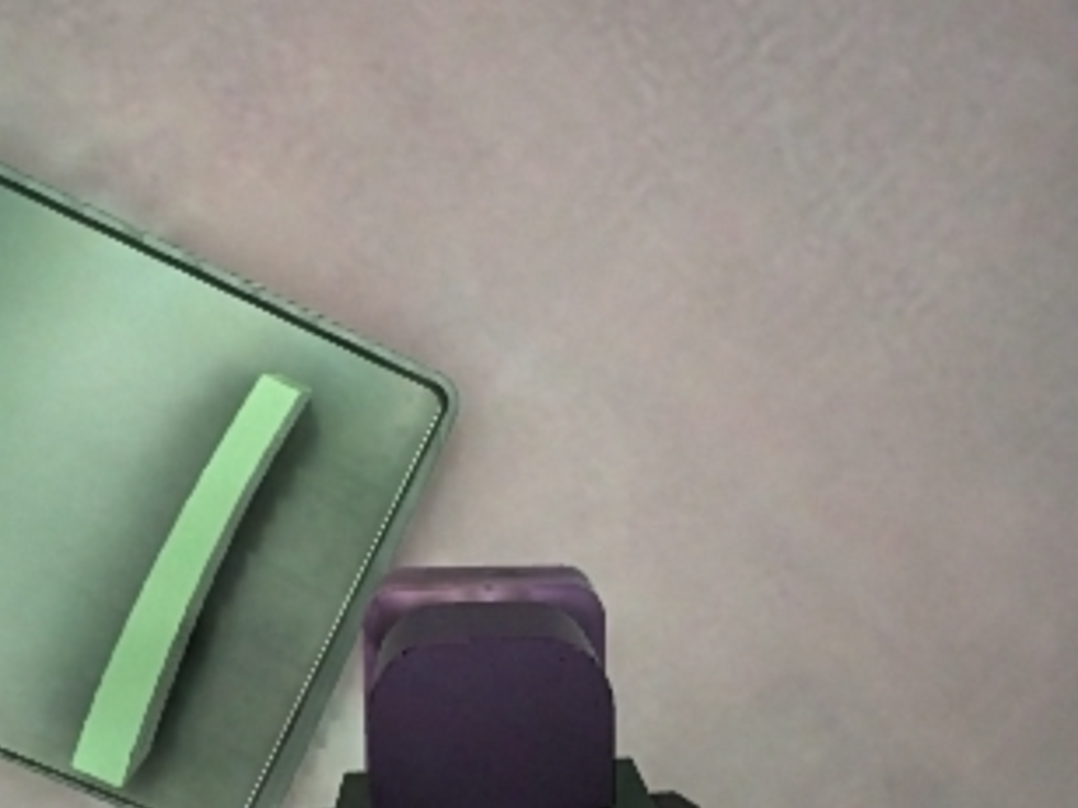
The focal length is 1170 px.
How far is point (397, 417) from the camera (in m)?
0.22
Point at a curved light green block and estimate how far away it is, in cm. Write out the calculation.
Location: (183, 578)
Edge pixels: (96, 776), (279, 374)
Size in pixels = sqrt((279 - 96)^2 + (776 - 374)^2) = 442 px
True size ≈ 7.7 cm
Distance = focal length * true size / size in pixels = 1170 * 7.7 / 442 = 20.4 cm
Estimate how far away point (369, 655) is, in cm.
15.3
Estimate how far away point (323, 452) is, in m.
0.22
